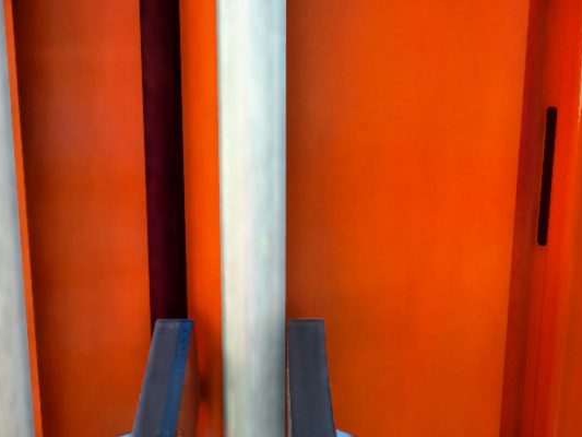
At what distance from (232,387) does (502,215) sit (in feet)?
0.271

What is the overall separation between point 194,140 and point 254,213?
0.020m

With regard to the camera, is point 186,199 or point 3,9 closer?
point 3,9

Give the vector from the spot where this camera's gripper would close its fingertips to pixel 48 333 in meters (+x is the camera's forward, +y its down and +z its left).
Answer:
(0.009, -0.002, 0.042)

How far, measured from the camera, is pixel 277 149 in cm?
12.0

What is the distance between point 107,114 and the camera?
138 millimetres

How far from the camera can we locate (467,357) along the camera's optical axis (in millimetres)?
175

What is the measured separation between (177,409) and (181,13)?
7.2cm

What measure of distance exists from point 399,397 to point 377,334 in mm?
19

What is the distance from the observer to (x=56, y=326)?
143 mm

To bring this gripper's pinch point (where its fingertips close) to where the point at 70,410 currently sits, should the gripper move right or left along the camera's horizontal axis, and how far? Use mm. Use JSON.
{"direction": "left", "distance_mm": 39}

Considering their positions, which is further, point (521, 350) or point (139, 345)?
point (521, 350)

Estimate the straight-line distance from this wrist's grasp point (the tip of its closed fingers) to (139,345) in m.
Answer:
0.028

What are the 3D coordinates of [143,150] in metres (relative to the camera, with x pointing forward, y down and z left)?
(0.141, -0.014, 0.031)

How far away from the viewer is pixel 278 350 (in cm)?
12.7

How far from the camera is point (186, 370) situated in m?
0.117

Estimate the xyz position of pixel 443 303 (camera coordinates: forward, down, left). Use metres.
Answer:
(0.169, 0.021, -0.038)

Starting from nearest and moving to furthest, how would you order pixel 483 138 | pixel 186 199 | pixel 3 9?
pixel 3 9 → pixel 186 199 → pixel 483 138

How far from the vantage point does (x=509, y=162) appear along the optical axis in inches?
6.57

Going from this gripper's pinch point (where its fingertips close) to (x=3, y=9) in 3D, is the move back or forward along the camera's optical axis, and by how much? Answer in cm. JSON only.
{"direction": "back", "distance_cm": 2.4}

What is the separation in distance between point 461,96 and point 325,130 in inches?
1.43

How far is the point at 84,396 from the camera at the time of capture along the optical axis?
0.487 ft

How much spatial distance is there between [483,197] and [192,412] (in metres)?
0.087

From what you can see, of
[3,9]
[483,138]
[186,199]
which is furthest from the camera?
[483,138]

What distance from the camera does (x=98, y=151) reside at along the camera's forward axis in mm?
139

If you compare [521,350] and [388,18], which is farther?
[521,350]

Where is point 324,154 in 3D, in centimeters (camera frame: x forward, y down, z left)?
(14.8, -1.4, -0.7)
